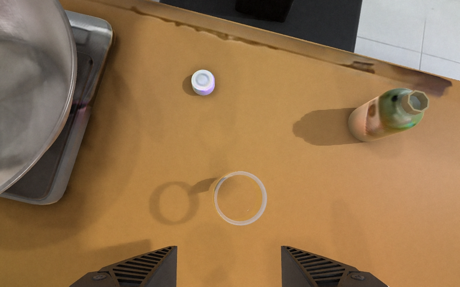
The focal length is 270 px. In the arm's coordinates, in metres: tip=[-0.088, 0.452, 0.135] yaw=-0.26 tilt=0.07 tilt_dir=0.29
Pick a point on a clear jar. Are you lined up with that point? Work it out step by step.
Clear jar: at (241, 204)
Spot straight below the gripper: (223, 239)
Gap right in the image ≈ 0.017 m
Gap up in the image ≈ 0.032 m
Image right, in the arm's axes = (cos(yaw), sin(yaw)) = (cos(-0.26), sin(-0.26)) = (0.966, -0.257)
Image up, in the arm's axes = (-sin(yaw), cos(yaw)) = (0.257, 0.966)
Move = gap right * image right + gap up * image up = 0.017 * (0.966, -0.257) + 0.032 * (0.257, 0.966) = (0.025, 0.027) m
New position = tip + move = (-0.088, 0.452) + (0.025, 0.027) = (-0.063, 0.479) m
Length of the move = sqrt(0.025^2 + 0.027^2) = 0.037 m
Lined up (within 0.02 m)? 0.037 >= 0.02, so no
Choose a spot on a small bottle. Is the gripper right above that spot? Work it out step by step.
Small bottle: at (406, 107)
Spot straight below the gripper: (223, 239)
Gap right in the image ≈ 0.140 m
Gap up in the image ≈ 0.108 m
Image right, in the arm's axes = (cos(yaw), sin(yaw)) = (cos(-0.26), sin(-0.26)) = (0.966, -0.257)
Image up, in the arm's axes = (-sin(yaw), cos(yaw)) = (0.257, 0.966)
Move = gap right * image right + gap up * image up = 0.140 * (0.966, -0.257) + 0.108 * (0.257, 0.966) = (0.163, 0.068) m
New position = tip + move = (-0.088, 0.452) + (0.163, 0.068) = (0.075, 0.520) m
Length of the move = sqrt(0.163^2 + 0.068^2) = 0.177 m
Lined up (within 0.02 m)? 0.177 >= 0.02, so no
